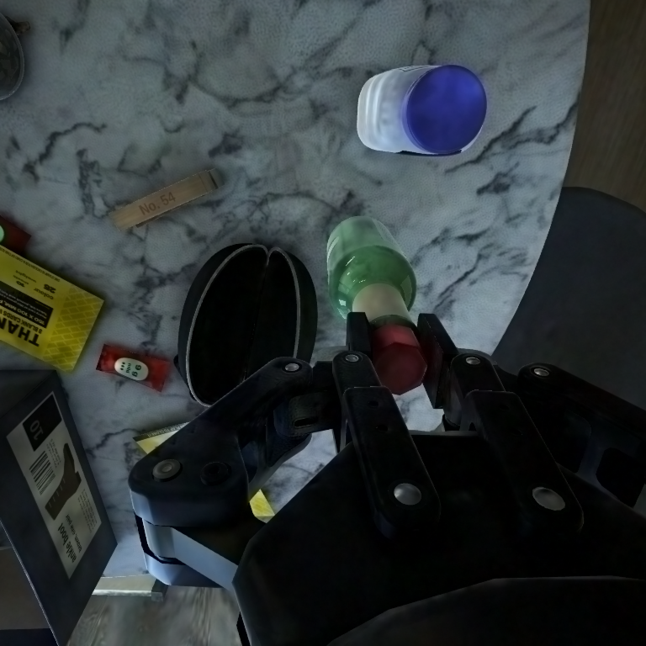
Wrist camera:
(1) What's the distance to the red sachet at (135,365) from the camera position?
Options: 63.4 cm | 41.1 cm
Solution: 41.1 cm
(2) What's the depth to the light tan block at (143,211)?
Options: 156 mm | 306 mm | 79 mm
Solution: 306 mm
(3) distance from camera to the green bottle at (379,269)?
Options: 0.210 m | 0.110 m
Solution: 0.210 m
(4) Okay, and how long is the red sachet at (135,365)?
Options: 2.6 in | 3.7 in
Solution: 2.6 in
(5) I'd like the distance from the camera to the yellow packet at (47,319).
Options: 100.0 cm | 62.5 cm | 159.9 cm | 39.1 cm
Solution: 39.1 cm
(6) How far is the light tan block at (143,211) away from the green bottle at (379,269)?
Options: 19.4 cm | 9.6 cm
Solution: 19.4 cm
